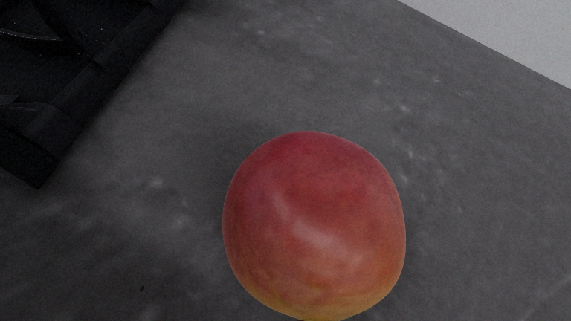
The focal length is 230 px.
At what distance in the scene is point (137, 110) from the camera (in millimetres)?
162

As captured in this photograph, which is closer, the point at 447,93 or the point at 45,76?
the point at 45,76

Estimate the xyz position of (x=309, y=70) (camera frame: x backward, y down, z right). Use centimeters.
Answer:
(-22.9, -9.0, 2.4)

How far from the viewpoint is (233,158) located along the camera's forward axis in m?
0.157

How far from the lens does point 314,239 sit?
0.065 metres

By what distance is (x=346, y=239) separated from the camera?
6.6 centimetres

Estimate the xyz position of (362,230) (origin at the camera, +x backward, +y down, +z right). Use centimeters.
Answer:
(-6.7, 2.1, 2.2)

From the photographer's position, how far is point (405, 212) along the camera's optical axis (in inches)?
6.35

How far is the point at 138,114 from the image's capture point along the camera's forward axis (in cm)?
16.1

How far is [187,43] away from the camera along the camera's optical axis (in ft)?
0.699

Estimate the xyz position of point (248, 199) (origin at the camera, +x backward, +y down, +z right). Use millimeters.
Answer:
(-77, 13, -12)

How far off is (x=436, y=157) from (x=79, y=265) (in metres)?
0.250

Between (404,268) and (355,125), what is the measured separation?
4.45 inches

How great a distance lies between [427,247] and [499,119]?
0.200 m

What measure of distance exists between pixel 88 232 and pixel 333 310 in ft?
0.409

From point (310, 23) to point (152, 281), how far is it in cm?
29.8

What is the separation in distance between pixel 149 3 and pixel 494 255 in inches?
13.00

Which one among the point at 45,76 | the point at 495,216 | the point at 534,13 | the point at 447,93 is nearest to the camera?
the point at 45,76

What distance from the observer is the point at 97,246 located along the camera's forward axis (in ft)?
0.376

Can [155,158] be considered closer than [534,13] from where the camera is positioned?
Yes

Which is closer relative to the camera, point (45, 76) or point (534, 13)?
point (45, 76)

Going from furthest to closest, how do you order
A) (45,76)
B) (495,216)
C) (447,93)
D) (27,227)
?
(447,93), (495,216), (45,76), (27,227)

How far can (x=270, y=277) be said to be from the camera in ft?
0.224
